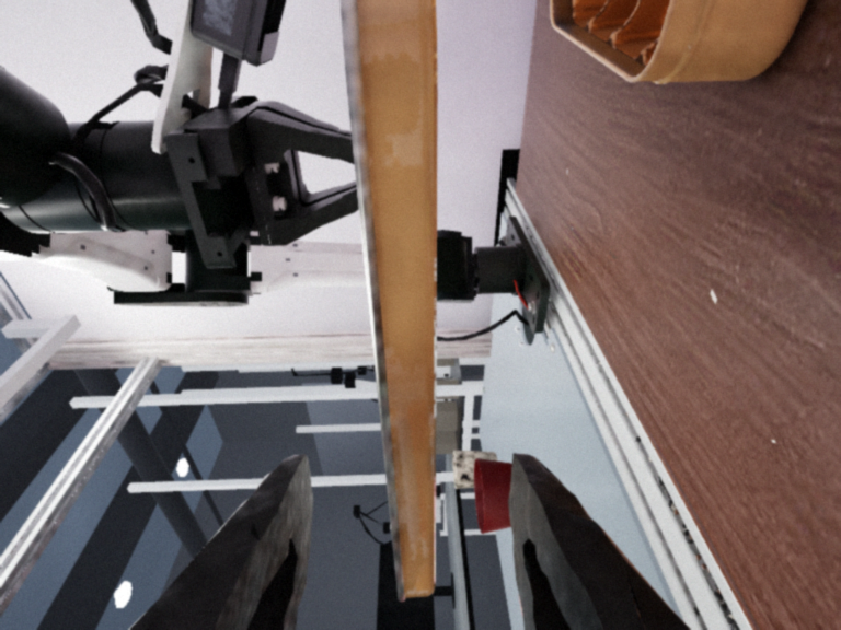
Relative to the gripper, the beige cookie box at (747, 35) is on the right.
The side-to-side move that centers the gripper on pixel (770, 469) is 164mm right.
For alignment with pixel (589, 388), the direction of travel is right.
